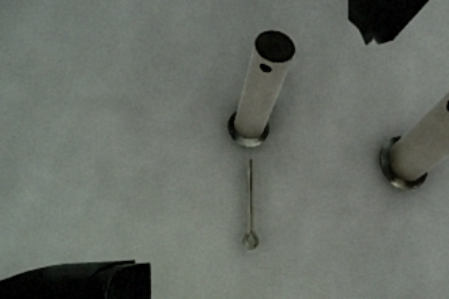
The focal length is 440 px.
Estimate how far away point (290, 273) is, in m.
0.178
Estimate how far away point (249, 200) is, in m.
0.184
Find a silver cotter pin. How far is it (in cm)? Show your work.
Location: (252, 223)
Endpoints: (250, 155), (250, 250)
Span in the image = 250 - 155 = 95 px
Physical span ~ 4.2 cm
Distance from the camera = focal length * physical span / span in the image = 440 * 4.2 / 95 = 19.5 cm
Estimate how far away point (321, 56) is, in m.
0.210
